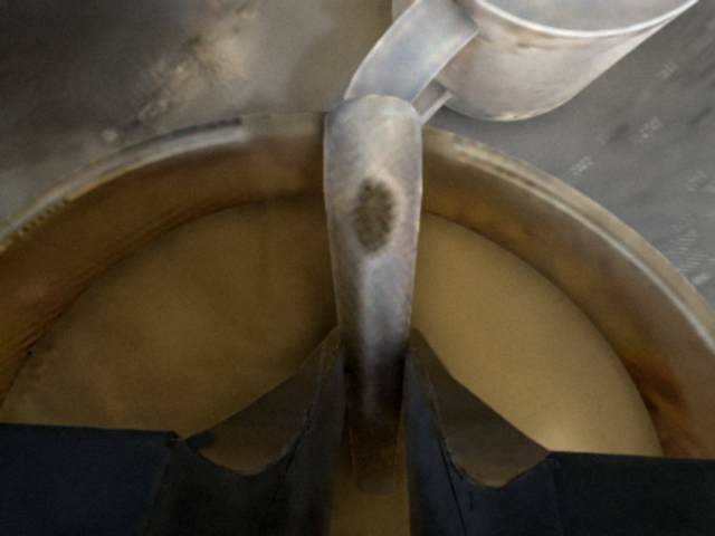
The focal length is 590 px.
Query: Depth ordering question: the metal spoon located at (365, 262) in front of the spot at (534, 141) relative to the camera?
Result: Yes
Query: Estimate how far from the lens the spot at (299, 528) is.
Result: Estimated at 8.8 centimeters.
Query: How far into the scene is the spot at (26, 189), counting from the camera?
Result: Looks like 20.1 centimeters.
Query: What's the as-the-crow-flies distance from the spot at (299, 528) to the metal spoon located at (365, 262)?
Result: Roughly 5.5 centimeters in a straight line.
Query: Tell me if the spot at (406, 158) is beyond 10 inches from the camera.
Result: No
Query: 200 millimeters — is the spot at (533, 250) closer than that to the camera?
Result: Yes
